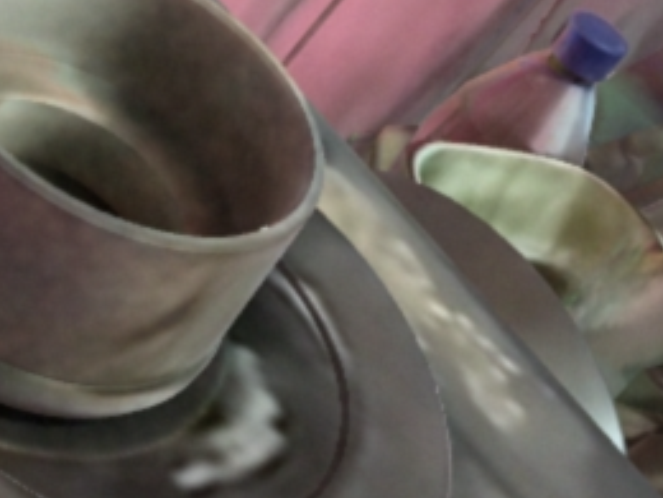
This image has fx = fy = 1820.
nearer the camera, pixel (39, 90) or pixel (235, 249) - pixel (235, 249)
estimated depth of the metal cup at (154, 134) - 8 inches
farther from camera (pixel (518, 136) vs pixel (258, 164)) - pixel (518, 136)
